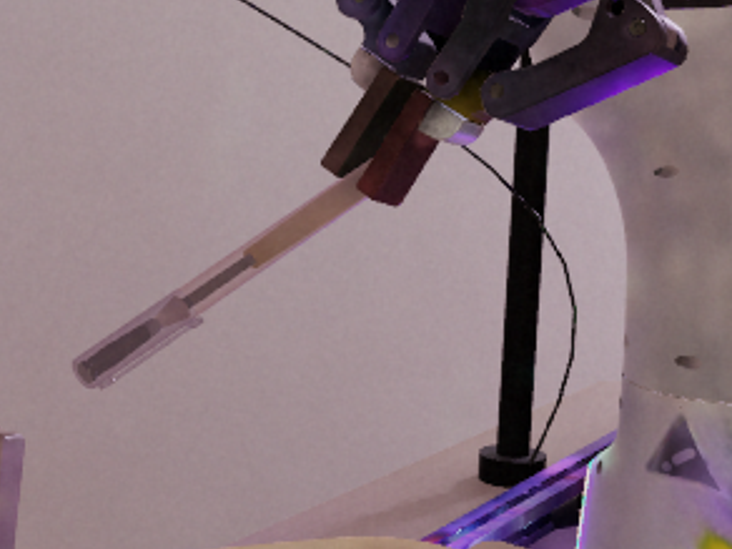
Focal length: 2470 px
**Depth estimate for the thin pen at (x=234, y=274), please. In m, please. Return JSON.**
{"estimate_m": 0.8}

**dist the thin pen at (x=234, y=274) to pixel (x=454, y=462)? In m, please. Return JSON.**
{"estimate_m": 1.1}

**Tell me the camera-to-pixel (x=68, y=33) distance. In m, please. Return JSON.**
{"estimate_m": 2.4}

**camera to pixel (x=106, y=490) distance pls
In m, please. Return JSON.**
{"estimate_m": 2.6}

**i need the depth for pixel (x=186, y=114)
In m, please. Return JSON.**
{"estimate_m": 2.6}

